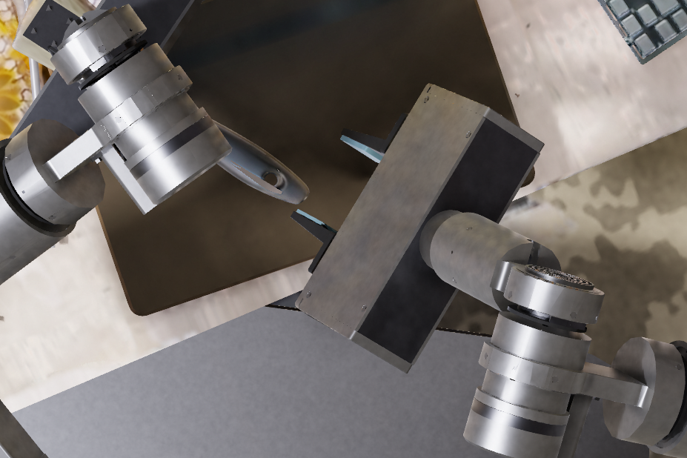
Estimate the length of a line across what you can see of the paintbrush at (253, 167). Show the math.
Physical span ≈ 2.4 cm
Endpoints: (244, 183), (264, 150)
Apparent span = √((264 − 244)² + (183 − 150)²) = 39 px
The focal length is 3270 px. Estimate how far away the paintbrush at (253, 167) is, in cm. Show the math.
Distance from the camera = focal length × physical span / apparent span = 3270 × 2.4 / 39 = 201.2 cm
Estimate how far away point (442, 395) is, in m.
2.589
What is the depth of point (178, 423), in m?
2.573
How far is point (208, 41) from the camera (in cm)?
207.0
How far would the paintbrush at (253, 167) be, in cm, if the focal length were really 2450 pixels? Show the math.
Distance from the camera = focal length × physical span / apparent span = 2450 × 2.4 / 39 = 150.8 cm
